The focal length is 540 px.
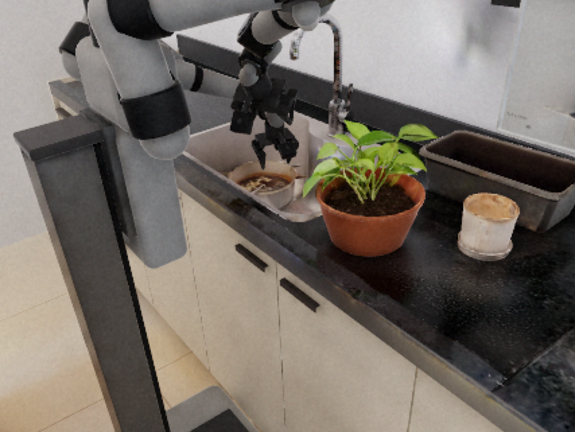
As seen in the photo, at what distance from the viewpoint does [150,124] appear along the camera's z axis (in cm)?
78.3

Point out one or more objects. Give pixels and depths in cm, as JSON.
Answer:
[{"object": "dark rectangular planter", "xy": [533, 191], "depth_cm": 109.6}, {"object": "large terracotta pot", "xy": [365, 226], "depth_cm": 104.1}]

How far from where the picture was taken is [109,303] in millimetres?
1028

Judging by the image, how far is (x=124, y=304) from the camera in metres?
1.051

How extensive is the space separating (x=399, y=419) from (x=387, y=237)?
0.347 metres

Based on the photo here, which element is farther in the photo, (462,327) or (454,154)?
(454,154)

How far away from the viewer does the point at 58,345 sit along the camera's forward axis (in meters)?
2.173

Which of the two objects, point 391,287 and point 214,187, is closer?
point 391,287

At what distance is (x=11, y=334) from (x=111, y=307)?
4.953ft

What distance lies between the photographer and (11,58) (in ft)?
8.283

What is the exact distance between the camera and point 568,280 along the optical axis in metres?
1.022

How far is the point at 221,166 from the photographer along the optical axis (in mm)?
1786

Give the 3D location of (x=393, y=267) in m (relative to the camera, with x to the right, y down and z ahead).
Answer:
(0.206, 0.101, 1.072)

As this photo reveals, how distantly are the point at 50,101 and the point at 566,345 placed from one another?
2.596m

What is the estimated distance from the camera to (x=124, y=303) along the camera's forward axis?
3.444ft

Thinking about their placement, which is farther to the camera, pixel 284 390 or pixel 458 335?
pixel 284 390

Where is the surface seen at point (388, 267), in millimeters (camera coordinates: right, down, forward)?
(196, 101, 1072)

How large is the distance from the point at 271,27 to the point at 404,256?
51.3cm
